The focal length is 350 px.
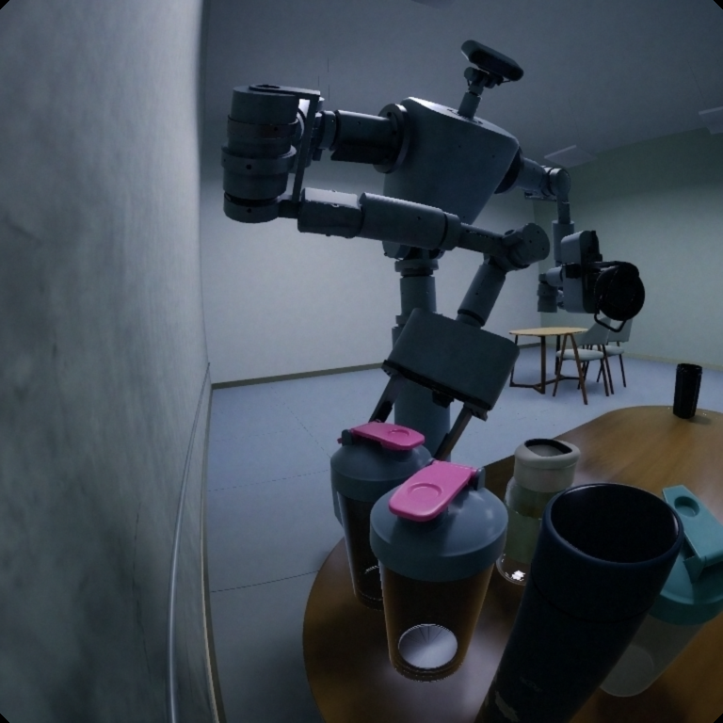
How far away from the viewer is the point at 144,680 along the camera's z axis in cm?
27.3

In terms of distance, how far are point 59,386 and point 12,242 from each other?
0.624 ft

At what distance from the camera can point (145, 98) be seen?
63.3 centimetres

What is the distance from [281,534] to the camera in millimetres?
1322

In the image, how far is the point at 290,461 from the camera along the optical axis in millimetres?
2065

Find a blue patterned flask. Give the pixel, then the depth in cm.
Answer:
(565,644), 8.9 cm

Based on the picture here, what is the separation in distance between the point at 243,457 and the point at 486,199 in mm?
2021

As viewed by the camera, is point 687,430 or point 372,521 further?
point 687,430

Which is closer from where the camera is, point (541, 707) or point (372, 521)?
point (541, 707)

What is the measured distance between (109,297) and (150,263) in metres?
0.470

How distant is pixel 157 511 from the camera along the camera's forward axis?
678 millimetres

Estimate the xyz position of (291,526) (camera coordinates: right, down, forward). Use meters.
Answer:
(-0.306, 0.721, 1.380)

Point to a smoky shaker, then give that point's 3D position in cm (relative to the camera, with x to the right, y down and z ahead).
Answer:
(432, 645), at (5.2, 20.6, 19.0)

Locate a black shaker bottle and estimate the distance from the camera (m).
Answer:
(689, 379), 0.635 m

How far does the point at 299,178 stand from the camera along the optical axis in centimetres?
31.6

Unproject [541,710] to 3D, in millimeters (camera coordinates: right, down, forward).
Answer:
(91, 177, 94)

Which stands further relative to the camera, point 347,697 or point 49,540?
point 49,540

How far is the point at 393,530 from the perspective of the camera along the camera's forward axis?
189 mm

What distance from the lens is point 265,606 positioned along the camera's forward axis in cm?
90.3

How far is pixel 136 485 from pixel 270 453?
167.9cm
